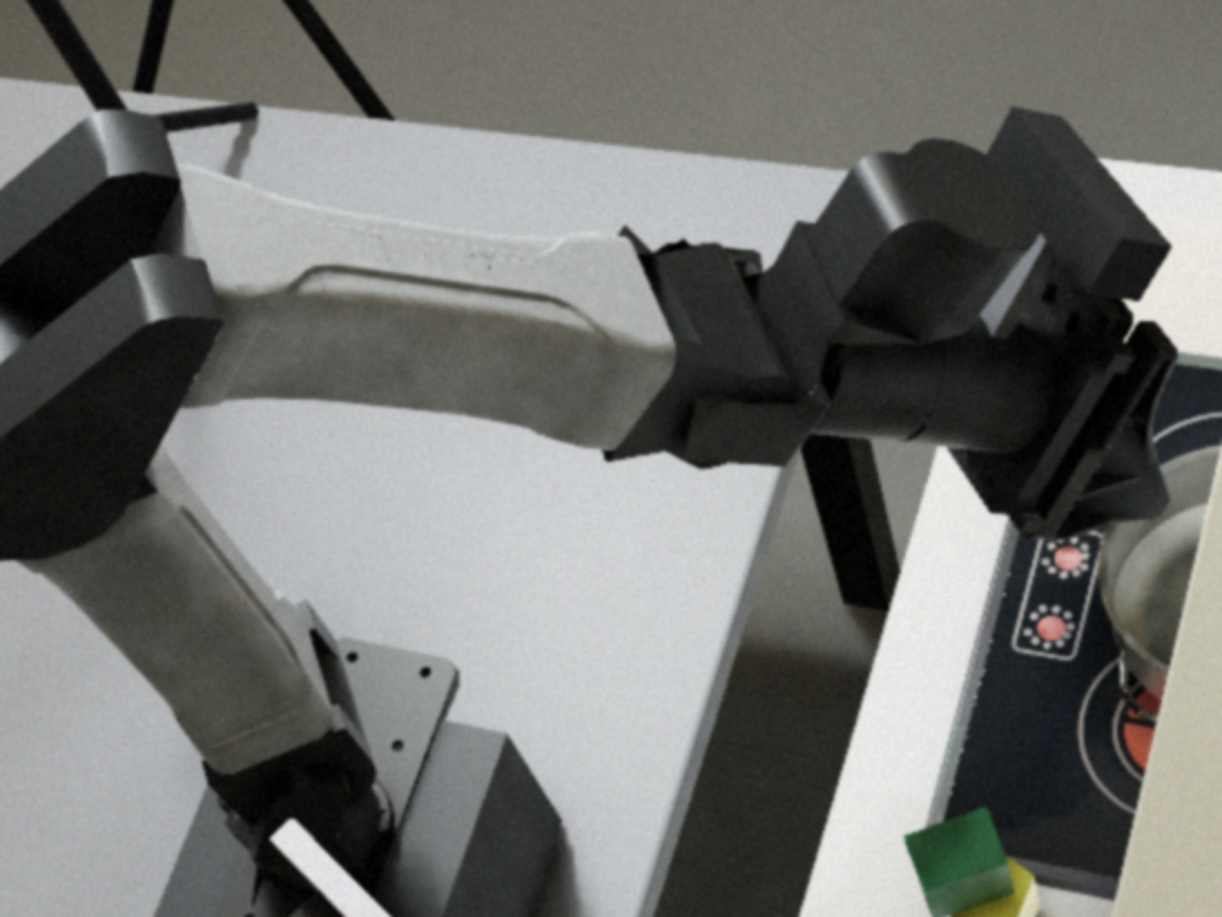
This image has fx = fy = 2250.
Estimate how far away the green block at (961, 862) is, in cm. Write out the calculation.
Physical size ≈ 3.6 cm
Edges: (918, 878), (1003, 849)
Size in the image = √((1003 − 918)² + (878 − 849)²) = 90 px
Depth = focal length × physical size / size in the image = 2250 × 3.6 / 90 = 90.0 cm
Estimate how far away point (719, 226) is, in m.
1.318
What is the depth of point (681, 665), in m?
1.197
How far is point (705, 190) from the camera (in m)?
1.332
